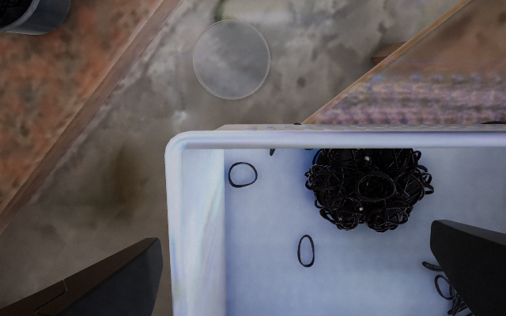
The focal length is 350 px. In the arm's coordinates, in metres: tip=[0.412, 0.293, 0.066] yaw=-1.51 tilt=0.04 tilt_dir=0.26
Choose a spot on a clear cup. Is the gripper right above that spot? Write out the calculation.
Clear cup: pixel (45, 13)
Where the gripper would land: (271, 163)
Error right in the picture ≈ -0.160 m
Error up in the picture ≈ 0.113 m
Picture right, in the arm's axes = (cos(yaw), sin(yaw)) = (cos(-1.51), sin(-1.51)) = (0.061, -0.998)
Picture up, in the arm's axes = (-sin(yaw), cos(yaw)) = (0.998, 0.061)
Move = error right * picture right + error up * picture up = -0.160 * (0.061, -0.998) + 0.113 * (0.998, 0.061) = (0.103, 0.167) m
New position = tip + move = (0.412, 0.293) + (0.103, 0.167) = (0.515, 0.460) m
Distance to move = sqrt(0.103^2 + 0.167^2) = 0.196 m
Lined up (within 0.02 m)? 0.196 >= 0.02, so no
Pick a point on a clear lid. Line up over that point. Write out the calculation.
Clear lid: pixel (238, 72)
Where the gripper would land: (271, 163)
Error right in the picture ≈ -0.023 m
Error up in the picture ≈ 0.068 m
Picture right, in the arm's axes = (cos(yaw), sin(yaw)) = (cos(-1.51), sin(-1.51)) = (0.061, -0.998)
Picture up, in the arm's axes = (-sin(yaw), cos(yaw)) = (0.998, 0.061)
Move = error right * picture right + error up * picture up = -0.023 * (0.061, -0.998) + 0.068 * (0.998, 0.061) = (0.066, 0.027) m
New position = tip + move = (0.412, 0.293) + (0.066, 0.027) = (0.478, 0.320) m
Distance to move = sqrt(0.066^2 + 0.027^2) = 0.071 m
Lined up before moving (within 0.02 m)? 0.071 >= 0.02, so no
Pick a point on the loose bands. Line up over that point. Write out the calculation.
Loose bands: pixel (456, 310)
Where the gripper would land: (271, 163)
Error right in the picture ≈ 0.128 m
Error up in the picture ≈ -0.116 m
Picture right, in the arm's axes = (cos(yaw), sin(yaw)) = (cos(-1.51), sin(-1.51)) = (0.061, -0.998)
Picture up, in the arm's axes = (-sin(yaw), cos(yaw)) = (0.998, 0.061)
Move = error right * picture right + error up * picture up = 0.128 * (0.061, -0.998) + (-0.116) * (0.998, 0.061) = (-0.108, -0.135) m
New position = tip + move = (0.412, 0.293) + (-0.108, -0.135) = (0.304, 0.158) m
Distance to move = sqrt((-0.108)^2 + (-0.135)^2) = 0.173 m
Lined up before moving (within 0.02 m)? 0.173 >= 0.02, so no
